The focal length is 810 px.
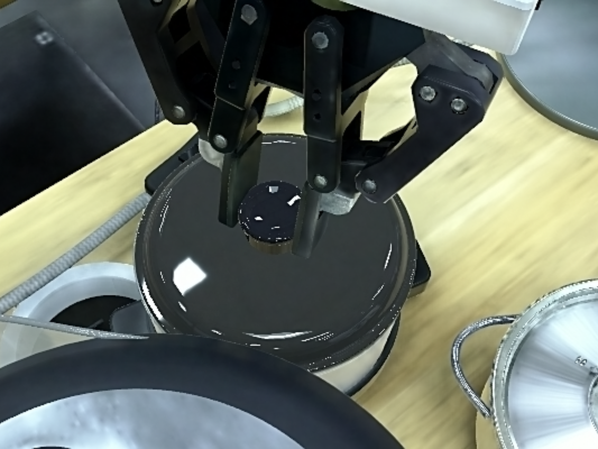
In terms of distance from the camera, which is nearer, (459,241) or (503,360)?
(503,360)

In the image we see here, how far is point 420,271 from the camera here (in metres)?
0.405

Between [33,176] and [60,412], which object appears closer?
[60,412]

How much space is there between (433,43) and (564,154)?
0.801 ft

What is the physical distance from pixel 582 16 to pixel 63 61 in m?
1.126

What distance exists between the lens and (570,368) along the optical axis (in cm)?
33.7

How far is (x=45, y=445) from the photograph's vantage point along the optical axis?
0.448ft

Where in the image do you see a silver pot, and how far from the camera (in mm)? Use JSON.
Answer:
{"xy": [486, 440], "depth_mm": 346}

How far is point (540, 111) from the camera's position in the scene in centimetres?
48.1

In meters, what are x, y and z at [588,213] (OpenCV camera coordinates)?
(0.158, -0.006, 0.446)

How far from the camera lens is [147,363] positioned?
0.149m

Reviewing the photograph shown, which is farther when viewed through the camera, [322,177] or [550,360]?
[550,360]

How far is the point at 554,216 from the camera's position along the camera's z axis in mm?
445

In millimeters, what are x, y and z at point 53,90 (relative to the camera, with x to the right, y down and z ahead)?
(-432, -236, 1411)

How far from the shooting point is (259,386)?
0.147m

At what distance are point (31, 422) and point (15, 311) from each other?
28.1 centimetres

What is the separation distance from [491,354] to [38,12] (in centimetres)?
133.9

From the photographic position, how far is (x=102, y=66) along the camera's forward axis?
4.866ft
